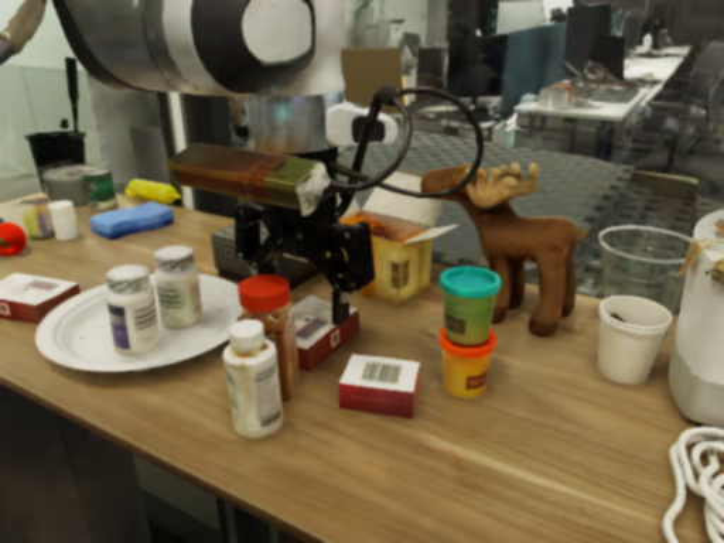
From the viewpoint of this photo, the black container seen at (x=67, y=147) is 109.8 cm away.
distance from the white bottle seen at (x=184, y=308) to the brown toy moose seen at (x=557, y=249) is roughly 39.4 cm
Out of the white bottle seen at (x=184, y=308) and the white cup seen at (x=625, y=357), the one further from the camera is the white bottle.
The estimated distance from the black container seen at (x=67, y=147) to the white cup seen at (x=625, y=357) is 101.7 cm.
The picture puts point (x=150, y=320) at a depth of 59.0 cm.
Of the brown toy moose seen at (x=557, y=249) and the small white red box seen at (x=396, y=376), the one nearer the lens is the small white red box.
Of point (x=423, y=204) and point (x=601, y=504), the one sitting further away is point (x=423, y=204).
By my estimate, point (x=198, y=299) is 64.5 cm from the camera.
